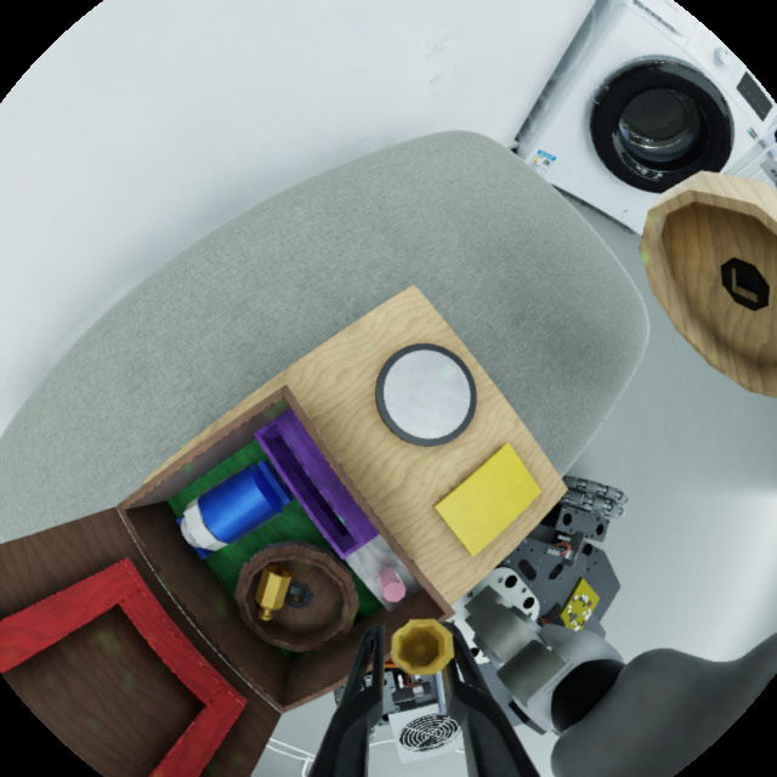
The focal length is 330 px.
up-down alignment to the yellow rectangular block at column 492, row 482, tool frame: 31 millimetres down.
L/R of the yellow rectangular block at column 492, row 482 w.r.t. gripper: Right.
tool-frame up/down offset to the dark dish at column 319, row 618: 80 millimetres down.
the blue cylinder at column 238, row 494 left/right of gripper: Left.
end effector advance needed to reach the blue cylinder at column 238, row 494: 64 millimetres.
